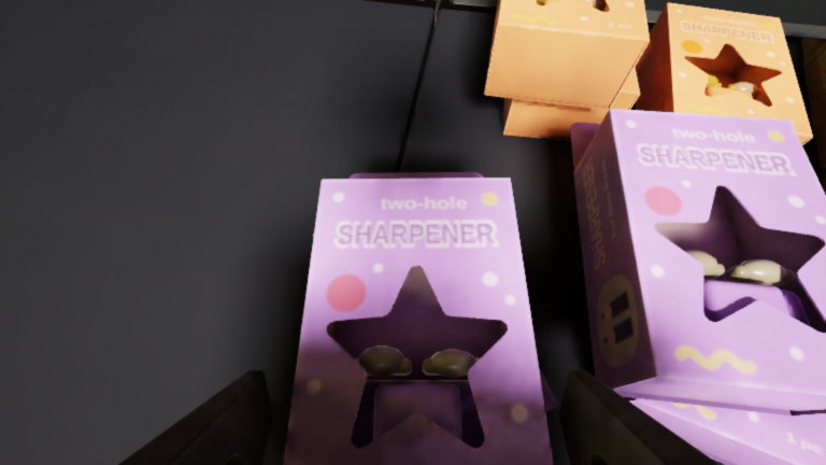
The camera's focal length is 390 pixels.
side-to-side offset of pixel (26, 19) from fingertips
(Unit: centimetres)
24.2 centimetres left
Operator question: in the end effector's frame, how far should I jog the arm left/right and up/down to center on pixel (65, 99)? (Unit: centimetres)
18.8 centimetres left, then 4.2 centimetres up
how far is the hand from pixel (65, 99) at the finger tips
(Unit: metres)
0.249 metres
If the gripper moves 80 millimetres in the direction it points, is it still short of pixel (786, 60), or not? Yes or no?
Yes
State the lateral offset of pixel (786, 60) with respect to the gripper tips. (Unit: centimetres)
16.2 centimetres right
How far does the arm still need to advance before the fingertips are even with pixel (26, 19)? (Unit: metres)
0.215 metres
